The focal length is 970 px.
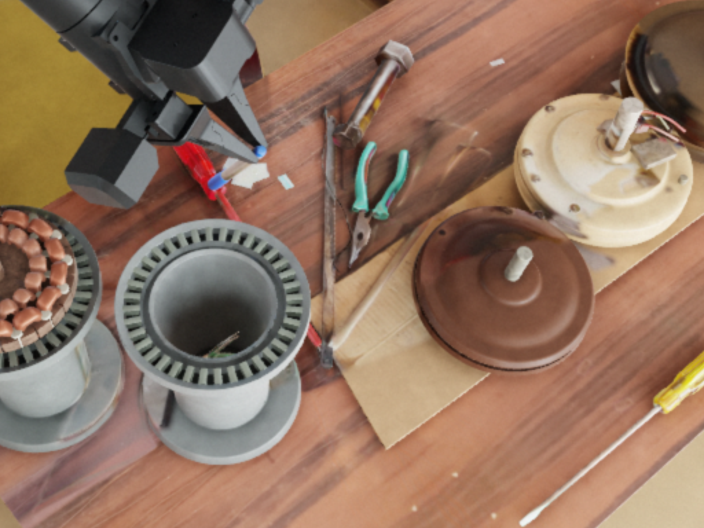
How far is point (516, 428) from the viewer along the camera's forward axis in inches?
36.46

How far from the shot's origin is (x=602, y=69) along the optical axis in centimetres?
117.5

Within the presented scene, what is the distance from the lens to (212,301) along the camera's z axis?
2.820 ft

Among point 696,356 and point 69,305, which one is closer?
point 69,305

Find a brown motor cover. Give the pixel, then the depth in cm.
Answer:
(530,294), 94.1 cm

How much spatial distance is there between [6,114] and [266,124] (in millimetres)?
528

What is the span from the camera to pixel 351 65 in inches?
45.31

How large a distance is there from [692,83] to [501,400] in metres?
0.427

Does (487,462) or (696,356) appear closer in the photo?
(487,462)

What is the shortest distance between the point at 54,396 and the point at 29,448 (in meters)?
0.059

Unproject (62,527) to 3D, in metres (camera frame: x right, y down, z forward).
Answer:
(-0.257, 0.234, 0.843)

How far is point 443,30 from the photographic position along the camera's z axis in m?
1.190

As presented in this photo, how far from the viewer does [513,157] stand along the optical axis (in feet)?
3.598

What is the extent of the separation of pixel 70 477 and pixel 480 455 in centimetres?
37.9

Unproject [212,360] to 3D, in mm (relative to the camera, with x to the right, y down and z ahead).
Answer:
(-109, 76, 751)

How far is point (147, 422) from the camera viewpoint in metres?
0.900

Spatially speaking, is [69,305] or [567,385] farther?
[567,385]

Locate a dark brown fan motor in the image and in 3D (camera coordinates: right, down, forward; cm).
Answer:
(679, 73), at (35.9, -20.8, 109.8)

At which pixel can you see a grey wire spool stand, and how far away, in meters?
(189, 288), 0.828 meters

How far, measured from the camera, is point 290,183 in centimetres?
105.3

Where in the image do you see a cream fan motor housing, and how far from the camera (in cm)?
(601, 179), 100.9 cm

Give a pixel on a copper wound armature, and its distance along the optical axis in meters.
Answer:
[14,270], 0.751 meters
